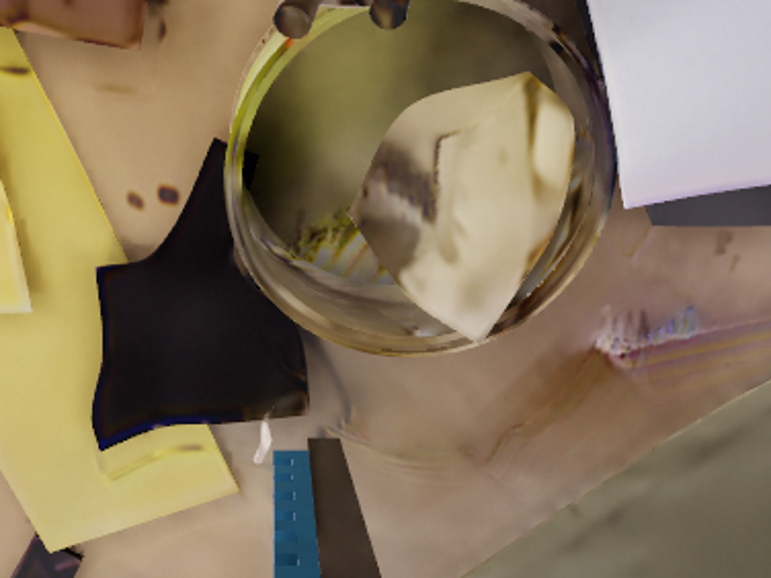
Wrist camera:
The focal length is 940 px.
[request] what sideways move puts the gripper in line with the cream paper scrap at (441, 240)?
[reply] right: 5.5 centimeters
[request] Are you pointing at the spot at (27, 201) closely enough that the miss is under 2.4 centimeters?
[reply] no
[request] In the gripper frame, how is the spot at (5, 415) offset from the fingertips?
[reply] left: 6.5 centimeters, then down: 5.6 centimeters, then forward: 17.2 centimeters
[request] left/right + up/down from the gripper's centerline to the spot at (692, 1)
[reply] right: 10.2 centimeters, then up: 6.1 centimeters
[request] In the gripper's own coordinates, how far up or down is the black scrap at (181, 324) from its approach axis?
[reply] down: 2.5 centimeters
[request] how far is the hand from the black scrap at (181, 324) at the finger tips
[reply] 16.4 centimeters
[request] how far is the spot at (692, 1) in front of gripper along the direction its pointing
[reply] 10.6 centimeters
